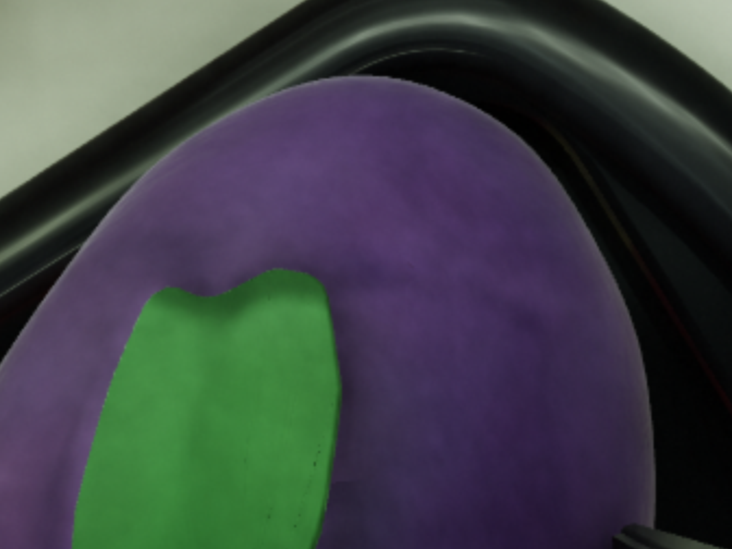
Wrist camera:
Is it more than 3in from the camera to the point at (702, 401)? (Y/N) Y
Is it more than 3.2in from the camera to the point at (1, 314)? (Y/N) Y
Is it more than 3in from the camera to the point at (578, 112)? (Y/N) Y
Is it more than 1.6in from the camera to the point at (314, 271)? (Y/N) Y
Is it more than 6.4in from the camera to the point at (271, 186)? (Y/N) N
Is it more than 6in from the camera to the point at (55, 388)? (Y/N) N
